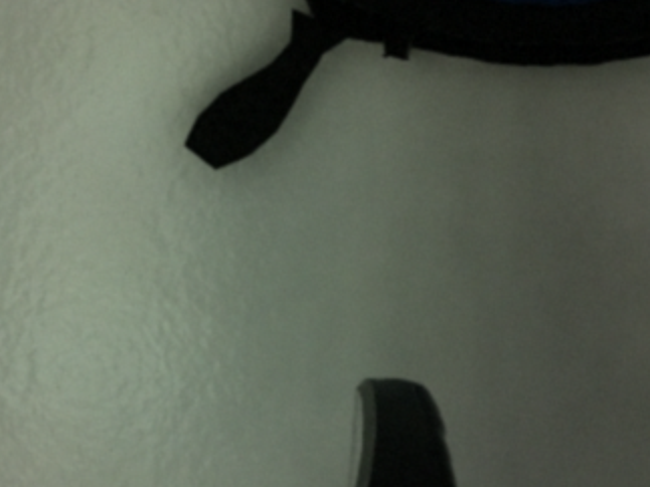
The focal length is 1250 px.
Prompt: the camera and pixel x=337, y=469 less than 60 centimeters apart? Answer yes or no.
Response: Yes.

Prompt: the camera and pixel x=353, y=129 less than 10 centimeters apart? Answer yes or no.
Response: No.

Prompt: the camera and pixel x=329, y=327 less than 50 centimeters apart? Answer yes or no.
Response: Yes.

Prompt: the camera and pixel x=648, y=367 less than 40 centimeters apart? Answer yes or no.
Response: Yes.

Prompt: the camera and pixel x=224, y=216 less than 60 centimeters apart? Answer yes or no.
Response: Yes.

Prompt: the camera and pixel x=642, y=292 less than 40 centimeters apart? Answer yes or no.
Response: Yes.

